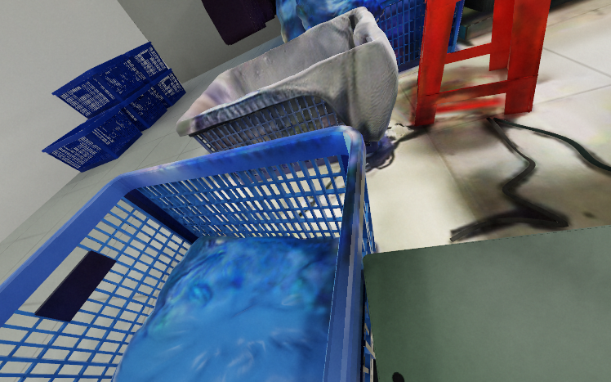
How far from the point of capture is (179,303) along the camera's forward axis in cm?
67.2

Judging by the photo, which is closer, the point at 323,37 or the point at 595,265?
the point at 595,265

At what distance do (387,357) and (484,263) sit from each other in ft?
0.54

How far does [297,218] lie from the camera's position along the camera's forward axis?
2.076ft

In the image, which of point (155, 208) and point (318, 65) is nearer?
point (318, 65)

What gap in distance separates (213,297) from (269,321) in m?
0.23

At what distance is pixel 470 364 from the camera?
0.693 ft

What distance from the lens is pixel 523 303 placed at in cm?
22.7

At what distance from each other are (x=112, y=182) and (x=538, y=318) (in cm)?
100.7

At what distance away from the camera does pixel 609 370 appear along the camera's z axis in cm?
18.0

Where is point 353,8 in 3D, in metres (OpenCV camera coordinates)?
(0.238, -0.915, 1.073)

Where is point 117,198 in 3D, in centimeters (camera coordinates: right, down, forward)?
(-63.0, 2.6, 70.2)

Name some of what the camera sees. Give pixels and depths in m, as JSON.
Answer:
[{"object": "black strip", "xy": [548, 213], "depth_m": 0.547}, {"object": "red plastic stool", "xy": [510, 18], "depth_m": 0.860}, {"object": "blue basket", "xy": [354, 319], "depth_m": 0.194}]

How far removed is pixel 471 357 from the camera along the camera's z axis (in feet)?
0.70

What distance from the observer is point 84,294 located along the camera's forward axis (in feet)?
1.97

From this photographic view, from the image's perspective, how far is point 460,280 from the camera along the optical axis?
0.26 m

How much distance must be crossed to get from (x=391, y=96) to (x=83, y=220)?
106.3cm

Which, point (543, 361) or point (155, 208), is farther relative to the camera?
point (155, 208)
